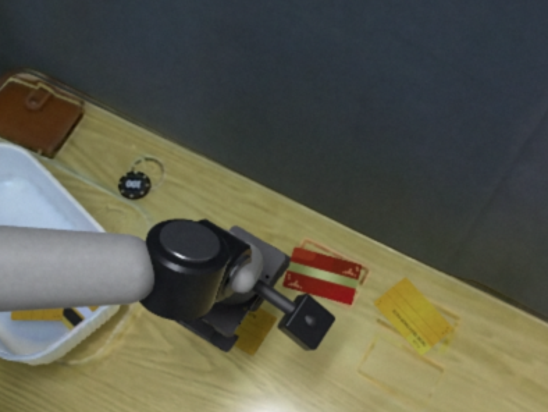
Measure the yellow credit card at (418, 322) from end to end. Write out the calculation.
Real size: about 8.6 cm
Opposite edges: (389, 289), (437, 342)
Size in pixels = sqrt((437 - 389)^2 + (342 - 289)^2) = 72 px
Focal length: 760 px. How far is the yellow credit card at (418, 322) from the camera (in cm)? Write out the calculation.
Depth = focal length * real size / size in pixels = 760 * 8.6 / 72 = 90.8 cm
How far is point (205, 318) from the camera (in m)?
0.734
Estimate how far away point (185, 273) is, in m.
0.558
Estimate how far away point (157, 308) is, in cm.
58.0
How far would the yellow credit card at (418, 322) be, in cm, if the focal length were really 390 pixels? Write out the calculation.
Depth = focal length * real size / size in pixels = 390 * 8.6 / 72 = 46.6 cm
